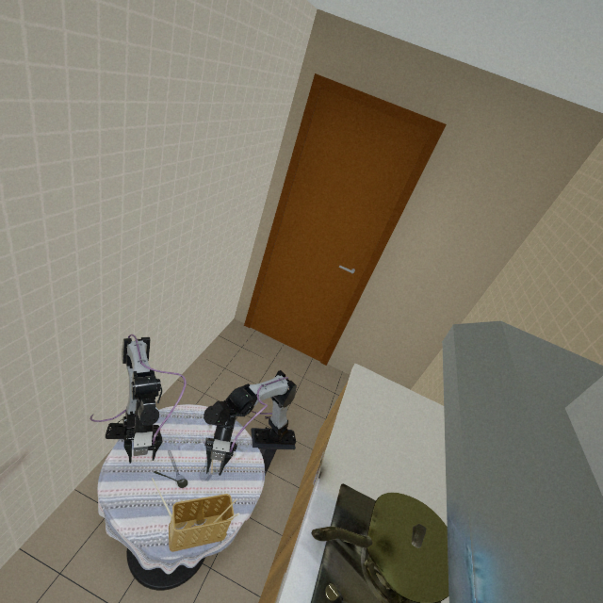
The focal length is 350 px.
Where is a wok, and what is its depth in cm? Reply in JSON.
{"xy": [394, 537], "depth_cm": 118.3}
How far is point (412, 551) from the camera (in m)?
1.16
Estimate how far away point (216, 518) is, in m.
1.31
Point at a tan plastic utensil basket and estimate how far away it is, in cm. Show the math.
Position in the image: (213, 535)
Edges: (168, 528), (231, 517)
Size in the image = sqrt((231 - 168)^2 + (528 - 517)^2) = 64 px
Real size ≈ 21.2 cm
Depth = focal length * real size / size in the image = 350 * 21.2 / 64 = 115.9 cm
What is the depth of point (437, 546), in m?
1.21
